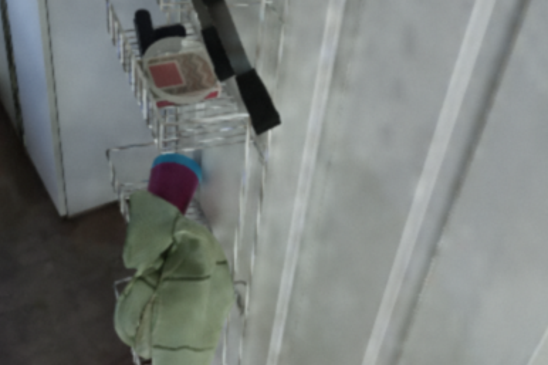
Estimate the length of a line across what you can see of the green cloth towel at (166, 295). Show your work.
Actual size ≈ 14.3 cm
Opposite edges: (123, 290), (232, 305)
Size in pixels = sqrt((232 - 123)^2 + (305 - 290)^2) = 110 px
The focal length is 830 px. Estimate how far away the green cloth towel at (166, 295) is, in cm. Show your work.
Depth = focal length * actual size / size in pixels = 830 * 14.3 / 110 = 107.9 cm
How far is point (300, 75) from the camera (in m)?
0.816
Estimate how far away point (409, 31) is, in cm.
61.2
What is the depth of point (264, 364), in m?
1.119
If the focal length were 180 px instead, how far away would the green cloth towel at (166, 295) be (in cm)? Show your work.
Depth = focal length * actual size / size in pixels = 180 * 14.3 / 110 = 23.4 cm
